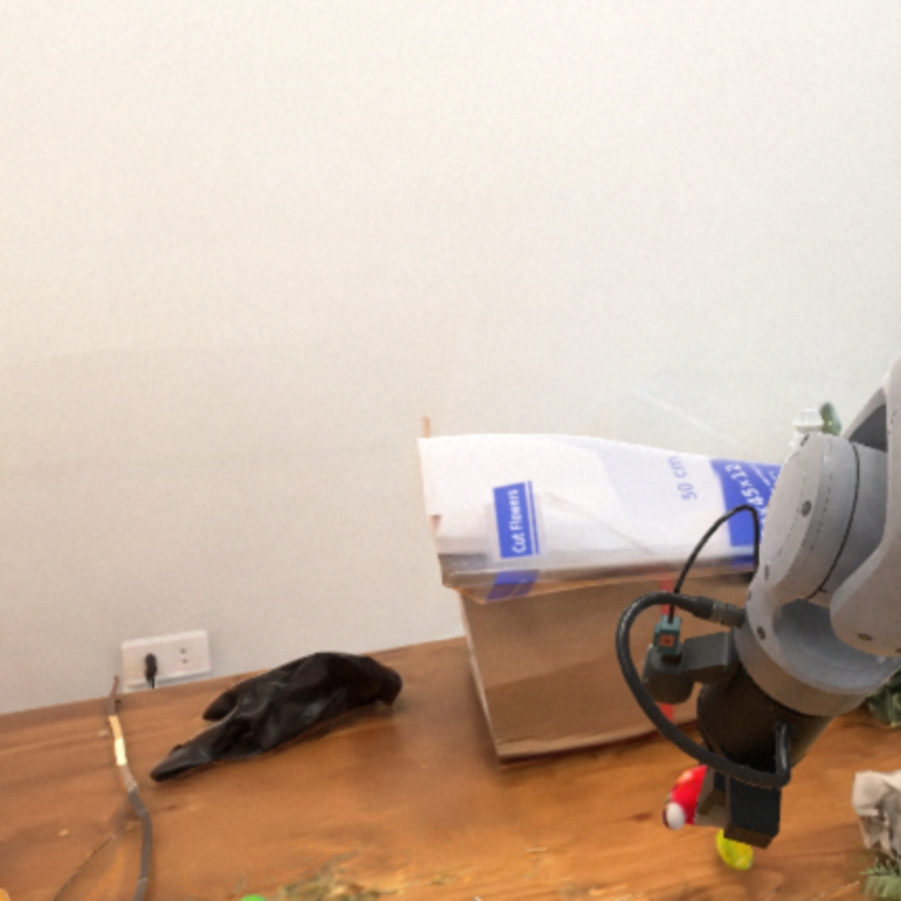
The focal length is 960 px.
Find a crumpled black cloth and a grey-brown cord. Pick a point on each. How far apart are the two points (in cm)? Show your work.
Crumpled black cloth: at (257, 703), depth ≈ 81.3 cm
Grey-brown cord: at (111, 712), depth ≈ 85.8 cm
Gap across the image ≈ 14.7 cm
Depth gap = 85.8 − 81.3 = 4.5 cm
Straight-line distance = √(gap across the image² + depth gap²) = √(14.7² + 4.5²) = 15.4 cm
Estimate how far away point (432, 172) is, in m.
1.460
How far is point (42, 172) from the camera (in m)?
1.310
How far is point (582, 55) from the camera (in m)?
1.482
